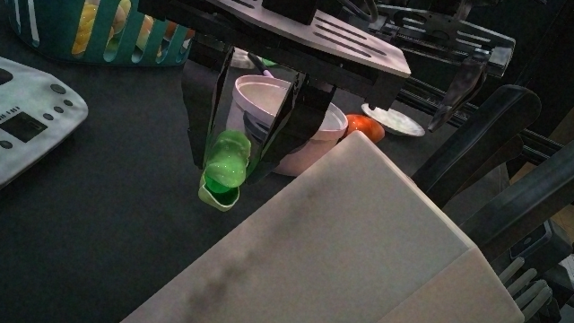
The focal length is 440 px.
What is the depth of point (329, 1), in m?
1.050
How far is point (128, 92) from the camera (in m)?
0.445
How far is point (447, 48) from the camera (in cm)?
45.7
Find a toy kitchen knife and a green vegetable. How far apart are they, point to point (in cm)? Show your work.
Toy kitchen knife: at (443, 175), depth ~ 15.1 cm
Green vegetable: at (233, 150), depth ~ 27.6 cm
Difference across the image ~ 8.9 cm
Depth difference = 27.6 - 15.1 = 12.5 cm
Distance = sqrt(difference across the image**2 + depth difference**2) = sqrt(8.9**2 + 12.5**2) = 15.3 cm
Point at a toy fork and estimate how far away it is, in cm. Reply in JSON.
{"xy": [527, 297], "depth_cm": 18.2}
